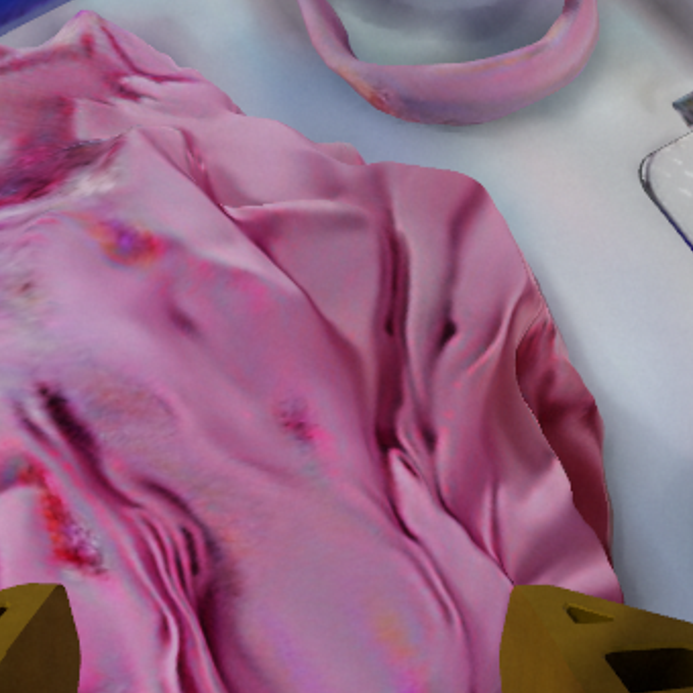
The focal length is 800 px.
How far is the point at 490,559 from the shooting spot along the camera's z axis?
21.6cm

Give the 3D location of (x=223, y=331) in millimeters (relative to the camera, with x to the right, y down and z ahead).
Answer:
(-37, -5, 236)

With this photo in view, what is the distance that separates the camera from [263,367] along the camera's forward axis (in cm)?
23.5

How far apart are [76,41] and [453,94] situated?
0.594 ft

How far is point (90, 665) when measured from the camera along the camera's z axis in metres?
0.20

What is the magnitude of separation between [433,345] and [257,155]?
4.03 inches

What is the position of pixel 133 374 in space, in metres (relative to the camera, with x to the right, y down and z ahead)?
(-0.058, 0.007, 0.213)

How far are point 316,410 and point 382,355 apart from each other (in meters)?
0.03

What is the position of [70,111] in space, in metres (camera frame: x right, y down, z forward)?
(-0.114, -0.100, 0.311)

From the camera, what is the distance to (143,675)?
0.19 metres

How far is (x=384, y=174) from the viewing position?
27.4 cm

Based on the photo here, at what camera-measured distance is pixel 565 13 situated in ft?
1.15

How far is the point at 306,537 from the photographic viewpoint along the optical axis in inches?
8.38

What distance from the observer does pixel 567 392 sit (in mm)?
283

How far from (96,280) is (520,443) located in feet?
0.47

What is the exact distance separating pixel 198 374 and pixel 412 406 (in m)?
0.06

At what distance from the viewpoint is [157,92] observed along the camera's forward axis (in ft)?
1.09

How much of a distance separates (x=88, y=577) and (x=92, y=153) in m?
0.15
